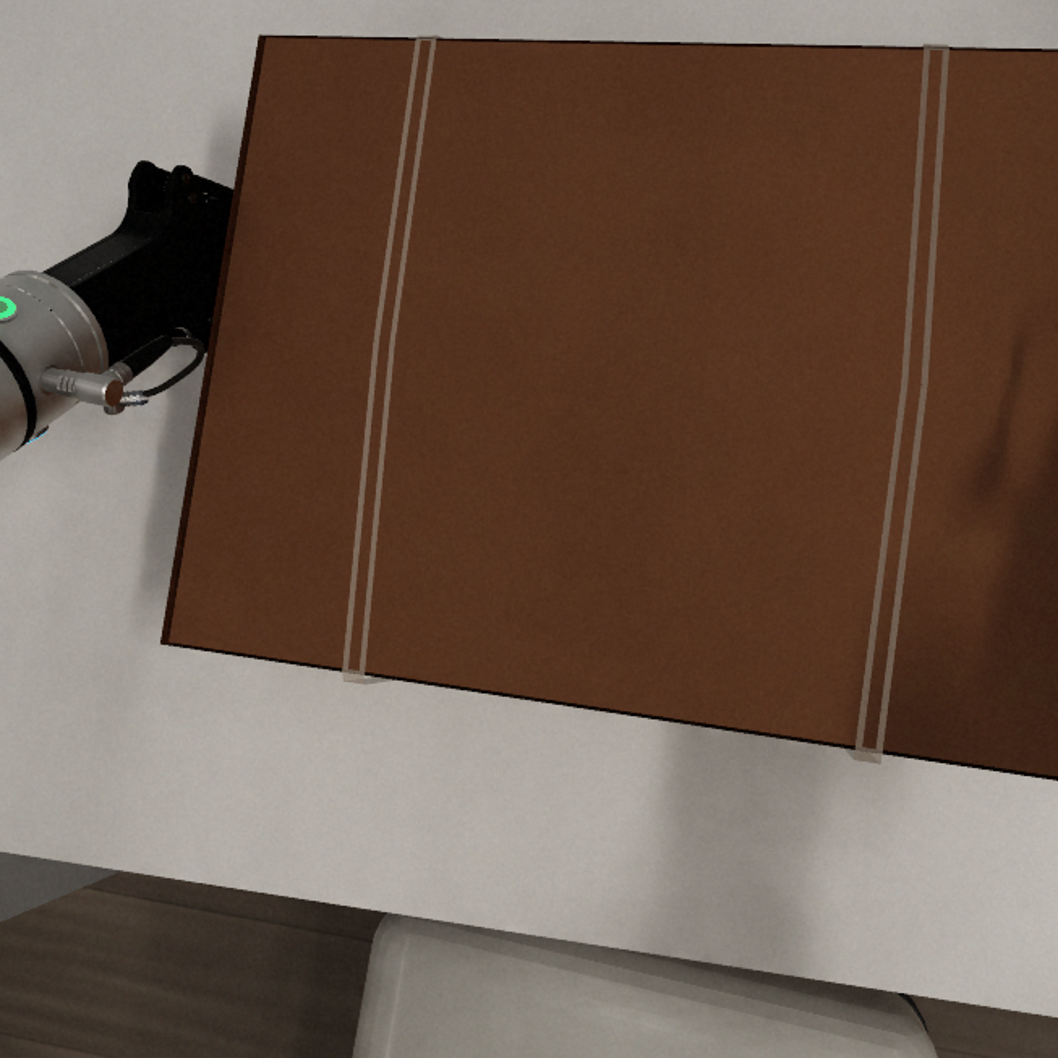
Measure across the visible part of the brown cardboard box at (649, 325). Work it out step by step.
Actual span ~ 28.2 cm
Edges: (635, 715), (660, 42)
Span in pixels = sqrt((660 - 635)**2 + (715 - 42)**2) = 673 px
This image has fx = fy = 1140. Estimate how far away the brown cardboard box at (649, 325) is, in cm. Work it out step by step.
Distance = focal length * actual span / span in pixels = 1140 * 28.2 / 673 = 47.8 cm
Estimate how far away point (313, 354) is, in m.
0.504
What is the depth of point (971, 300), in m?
0.449
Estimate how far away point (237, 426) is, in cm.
50.5
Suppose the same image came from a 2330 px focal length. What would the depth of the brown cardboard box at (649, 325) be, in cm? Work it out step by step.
Distance = focal length * actual span / span in pixels = 2330 * 28.2 / 673 = 97.6 cm
